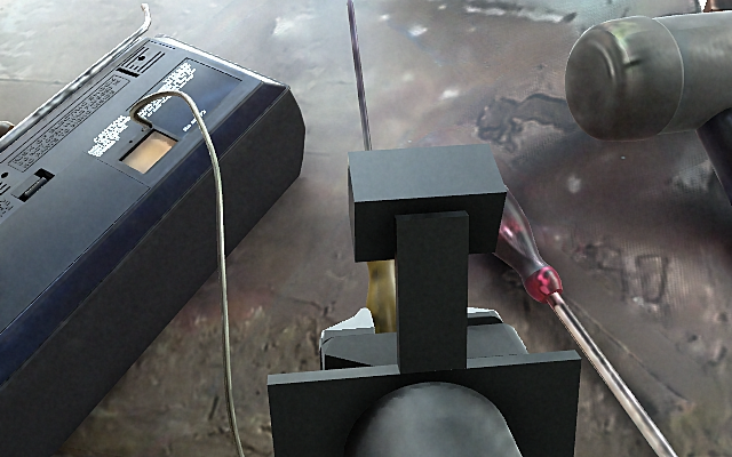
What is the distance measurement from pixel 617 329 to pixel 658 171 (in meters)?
0.124

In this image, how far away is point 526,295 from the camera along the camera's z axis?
407mm

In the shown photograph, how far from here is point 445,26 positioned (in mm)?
557

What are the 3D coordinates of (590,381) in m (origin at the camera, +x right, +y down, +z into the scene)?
(0.122, 0.083, 0.372)

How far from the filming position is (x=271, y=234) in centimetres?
45.0

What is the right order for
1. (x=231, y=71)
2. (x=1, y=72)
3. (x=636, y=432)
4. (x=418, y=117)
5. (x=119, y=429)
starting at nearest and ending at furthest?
(x=636, y=432) → (x=119, y=429) → (x=231, y=71) → (x=418, y=117) → (x=1, y=72)

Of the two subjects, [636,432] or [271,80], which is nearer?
[636,432]

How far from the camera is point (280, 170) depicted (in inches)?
17.98

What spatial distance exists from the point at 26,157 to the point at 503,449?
12.61 inches

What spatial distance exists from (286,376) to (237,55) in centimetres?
39.7

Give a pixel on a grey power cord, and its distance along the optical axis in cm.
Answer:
[219,205], 34.4 cm

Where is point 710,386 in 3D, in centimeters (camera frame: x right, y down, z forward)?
(18.3, 8.4, 36.4)

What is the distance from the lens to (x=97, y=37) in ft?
1.943

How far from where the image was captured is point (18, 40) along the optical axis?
60.0 cm

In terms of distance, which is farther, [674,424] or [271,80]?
[271,80]

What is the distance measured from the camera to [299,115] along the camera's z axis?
0.453m

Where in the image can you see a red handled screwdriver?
(522, 247)

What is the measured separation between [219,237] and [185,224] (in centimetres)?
6.5

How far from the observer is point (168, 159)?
0.376 metres
